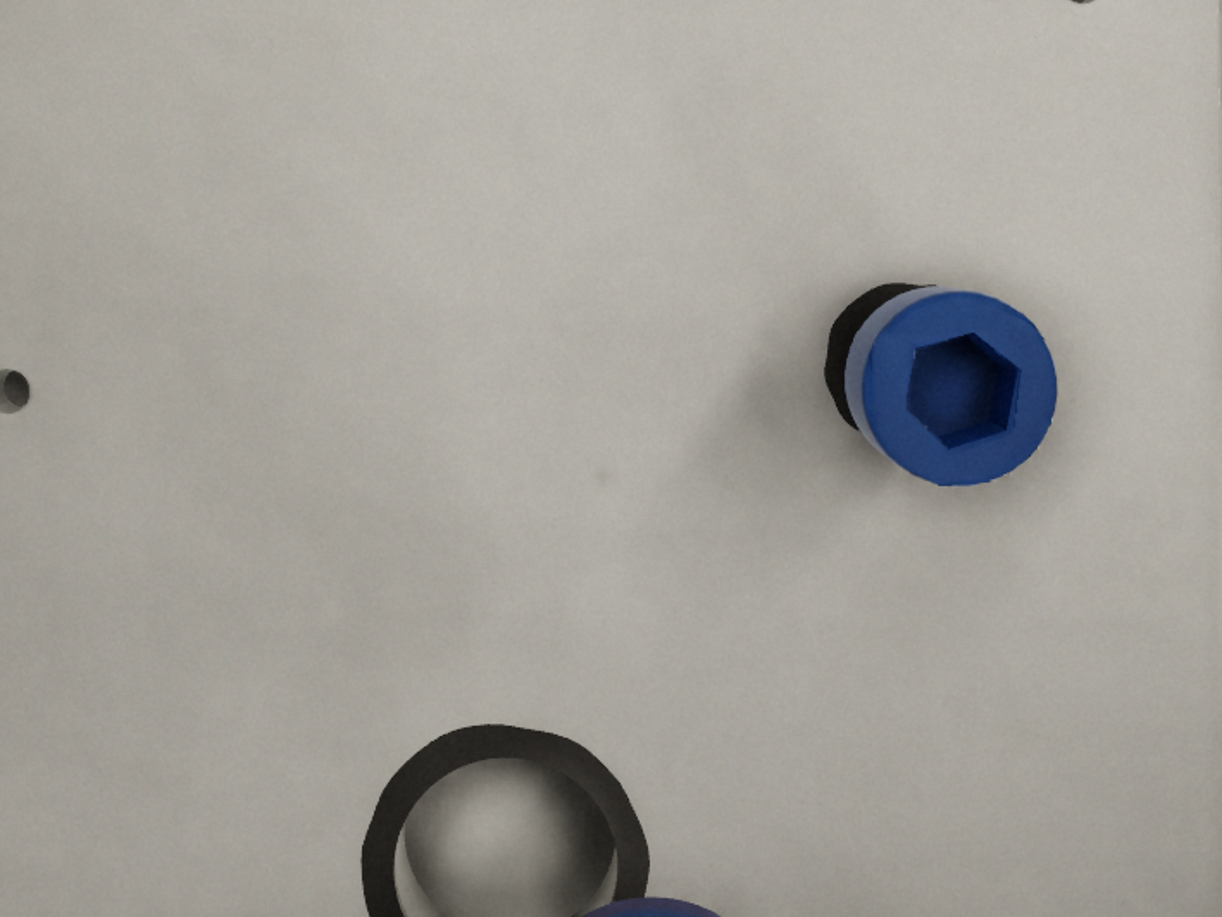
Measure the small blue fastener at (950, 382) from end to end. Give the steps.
True span ≈ 1.4 cm
Edges: (870, 315), (1033, 451)
Apparent span = √((1033 - 870)² + (451 - 315)²) = 212 px
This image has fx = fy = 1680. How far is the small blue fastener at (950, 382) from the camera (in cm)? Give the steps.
Distance from the camera = focal length × true span / apparent span = 1680 × 1.4 / 212 = 11.1 cm
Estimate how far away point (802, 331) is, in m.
0.13
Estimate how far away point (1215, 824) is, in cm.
12.9
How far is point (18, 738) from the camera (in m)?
0.13
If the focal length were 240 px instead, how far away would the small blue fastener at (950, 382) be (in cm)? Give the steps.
Distance from the camera = focal length × true span / apparent span = 240 × 1.4 / 212 = 1.6 cm
